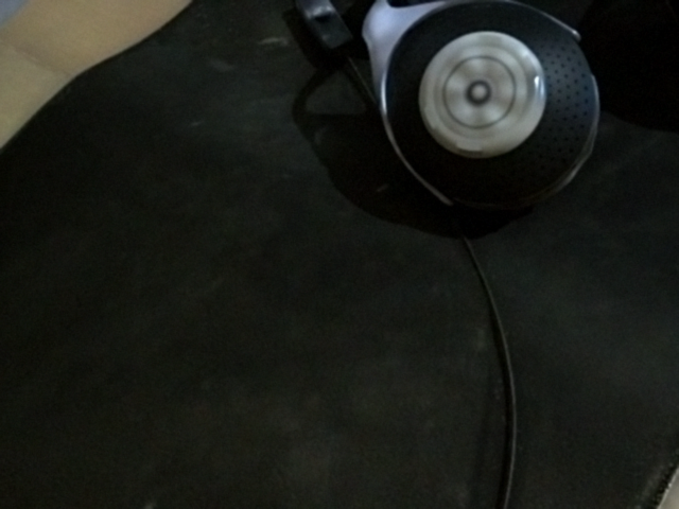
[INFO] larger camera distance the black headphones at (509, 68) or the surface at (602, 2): The surface at (602, 2).
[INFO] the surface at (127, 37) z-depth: 21.6 inches.
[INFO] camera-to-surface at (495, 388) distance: 14.5 inches.
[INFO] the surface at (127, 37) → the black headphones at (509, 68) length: 11.7 inches.
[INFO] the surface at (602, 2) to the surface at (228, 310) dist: 12.0 inches.
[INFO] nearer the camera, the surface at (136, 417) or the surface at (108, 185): The surface at (136, 417).
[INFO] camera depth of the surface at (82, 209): 17.8 inches.
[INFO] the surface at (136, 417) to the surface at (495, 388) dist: 6.9 inches.
